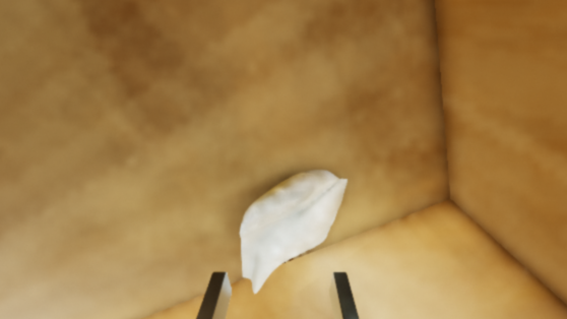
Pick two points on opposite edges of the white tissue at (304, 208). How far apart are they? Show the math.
Actual size ≈ 8.6 cm
Edge pixels: (241, 257), (344, 178)
Size in pixels = sqrt((344 - 241)^2 + (257 - 178)^2) = 130 px
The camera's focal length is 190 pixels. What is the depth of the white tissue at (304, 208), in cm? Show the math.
Depth = focal length * actual size / size in pixels = 190 * 8.6 / 130 = 12.6 cm
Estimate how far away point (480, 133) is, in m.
0.095
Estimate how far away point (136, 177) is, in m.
0.121
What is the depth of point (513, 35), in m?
0.063
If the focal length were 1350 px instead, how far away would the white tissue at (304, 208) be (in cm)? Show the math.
Depth = focal length * actual size / size in pixels = 1350 * 8.6 / 130 = 89.3 cm
